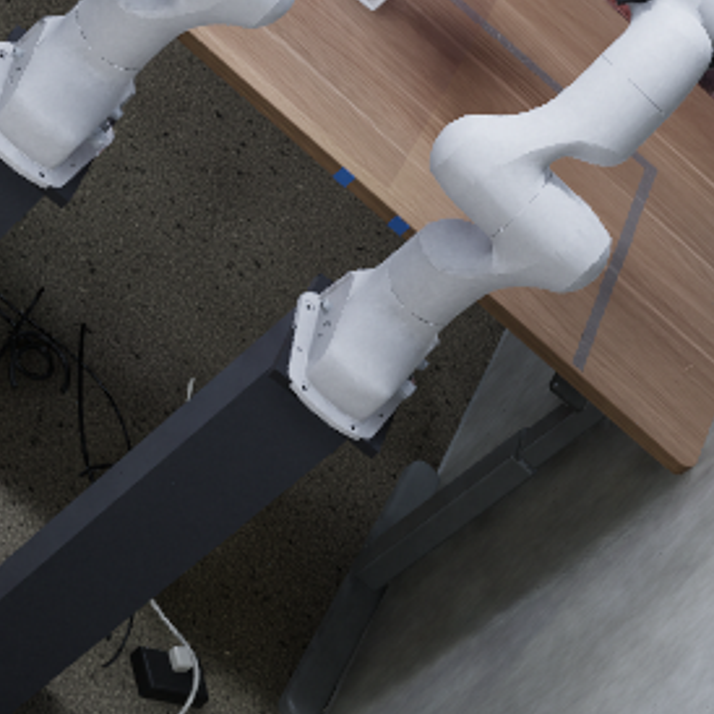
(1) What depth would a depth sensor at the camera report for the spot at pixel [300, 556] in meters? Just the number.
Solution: 5.4
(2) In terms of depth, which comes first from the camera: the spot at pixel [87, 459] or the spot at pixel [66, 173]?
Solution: spot at pixel [66, 173]
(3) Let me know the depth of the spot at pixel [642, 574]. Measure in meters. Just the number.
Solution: 4.4
